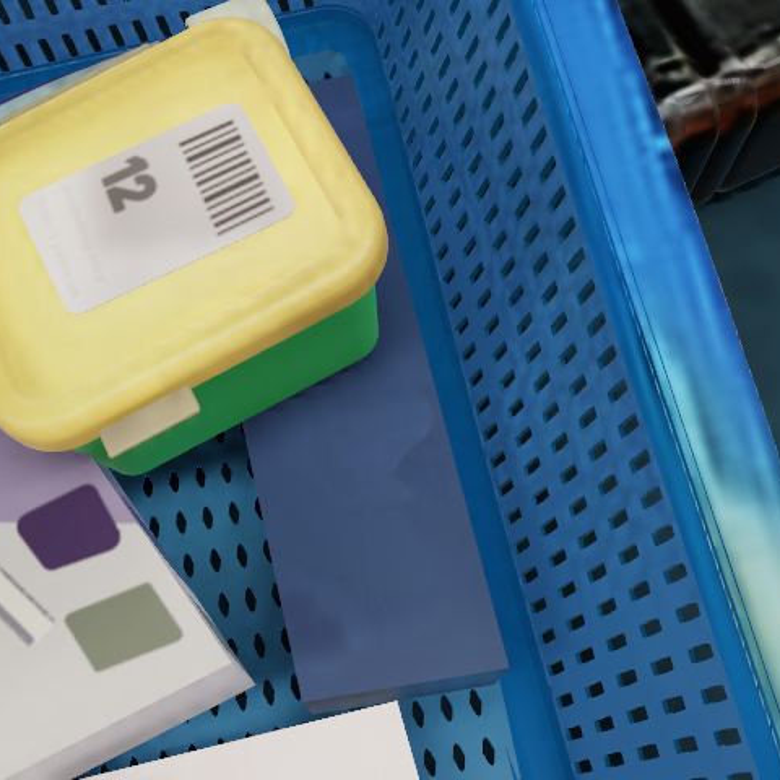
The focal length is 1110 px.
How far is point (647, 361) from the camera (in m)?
0.21
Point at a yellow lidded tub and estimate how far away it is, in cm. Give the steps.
Position in the image: (60, 288)
Endpoints: (65, 84), (242, 420)
Apparent span = sqrt((242 - 65)^2 + (420 - 84)^2) = 380 px
Physical span: about 8.3 cm
Depth = focal length * physical span / apparent span = 1110 * 8.3 / 380 = 24.2 cm
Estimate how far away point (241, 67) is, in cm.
23.1
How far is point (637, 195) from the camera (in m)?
0.23
